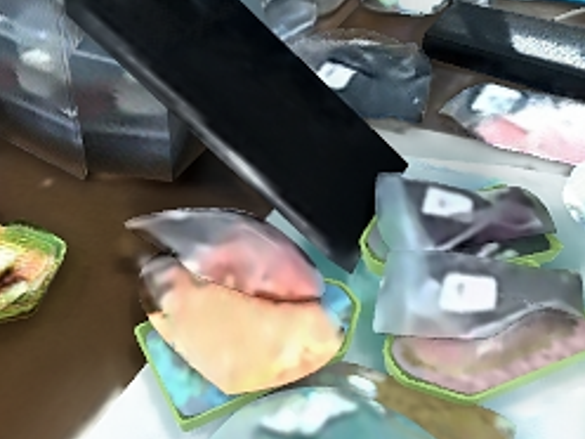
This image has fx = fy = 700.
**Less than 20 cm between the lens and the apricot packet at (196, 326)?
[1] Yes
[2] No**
[2] No

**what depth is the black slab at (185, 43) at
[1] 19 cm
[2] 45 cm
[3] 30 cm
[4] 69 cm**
[3] 30 cm

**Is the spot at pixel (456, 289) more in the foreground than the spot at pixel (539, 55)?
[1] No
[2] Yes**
[2] Yes

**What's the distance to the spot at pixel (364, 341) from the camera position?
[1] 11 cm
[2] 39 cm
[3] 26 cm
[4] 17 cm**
[3] 26 cm

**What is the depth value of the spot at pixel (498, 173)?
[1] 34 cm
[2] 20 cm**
[1] 34 cm

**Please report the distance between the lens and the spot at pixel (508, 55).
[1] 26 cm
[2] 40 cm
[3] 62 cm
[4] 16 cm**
[2] 40 cm

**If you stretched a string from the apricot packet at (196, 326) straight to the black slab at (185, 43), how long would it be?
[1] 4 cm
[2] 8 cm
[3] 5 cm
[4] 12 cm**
[4] 12 cm

